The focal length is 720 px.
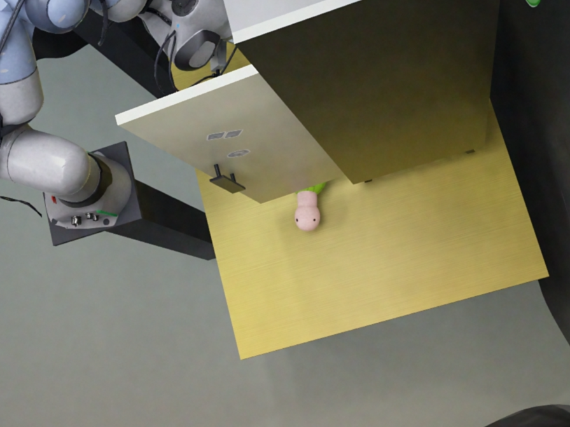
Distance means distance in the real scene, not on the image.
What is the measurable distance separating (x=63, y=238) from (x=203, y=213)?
737 mm

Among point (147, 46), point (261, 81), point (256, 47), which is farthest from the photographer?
point (147, 46)

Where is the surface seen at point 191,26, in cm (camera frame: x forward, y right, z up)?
(148.4, -19.1, 38.2)

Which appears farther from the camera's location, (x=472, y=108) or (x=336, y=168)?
(x=336, y=168)

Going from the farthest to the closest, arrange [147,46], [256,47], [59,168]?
[147,46] > [59,168] > [256,47]

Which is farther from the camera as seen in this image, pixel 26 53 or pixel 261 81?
pixel 26 53

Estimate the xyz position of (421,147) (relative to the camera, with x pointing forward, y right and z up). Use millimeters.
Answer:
(1546, 292, 142)

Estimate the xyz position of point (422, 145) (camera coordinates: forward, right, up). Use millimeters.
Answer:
(1533, 292, 145)

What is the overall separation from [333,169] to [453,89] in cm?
47.8

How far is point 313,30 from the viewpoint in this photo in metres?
0.87

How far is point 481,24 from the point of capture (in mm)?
974

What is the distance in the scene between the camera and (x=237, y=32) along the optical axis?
2.795ft

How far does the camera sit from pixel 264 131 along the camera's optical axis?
1256 mm

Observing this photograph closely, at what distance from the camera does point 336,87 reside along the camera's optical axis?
107.1 centimetres

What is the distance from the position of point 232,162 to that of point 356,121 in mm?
261

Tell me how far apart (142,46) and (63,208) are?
835 mm

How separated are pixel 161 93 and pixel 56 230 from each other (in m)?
1.03

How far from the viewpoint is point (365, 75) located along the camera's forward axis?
1.05m

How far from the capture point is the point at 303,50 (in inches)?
36.03

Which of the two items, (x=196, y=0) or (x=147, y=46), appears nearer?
(x=196, y=0)

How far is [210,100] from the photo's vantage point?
1.05 meters

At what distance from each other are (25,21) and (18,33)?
3.9 centimetres

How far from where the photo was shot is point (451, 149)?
1.64 metres
